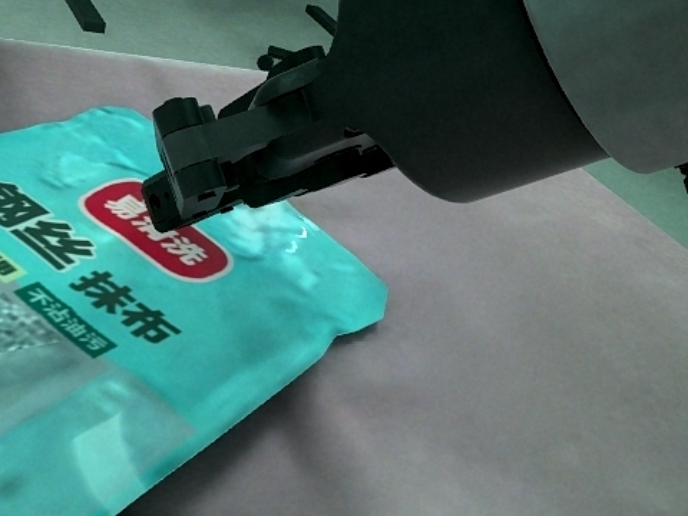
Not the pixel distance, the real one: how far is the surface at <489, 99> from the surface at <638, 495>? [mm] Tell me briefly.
About 187 mm apart.

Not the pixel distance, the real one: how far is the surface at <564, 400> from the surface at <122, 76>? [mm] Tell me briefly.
About 288 mm apart.

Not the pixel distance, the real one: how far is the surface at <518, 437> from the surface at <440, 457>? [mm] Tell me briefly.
About 40 mm apart.

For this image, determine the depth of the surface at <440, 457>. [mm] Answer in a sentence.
It's 243 mm away.

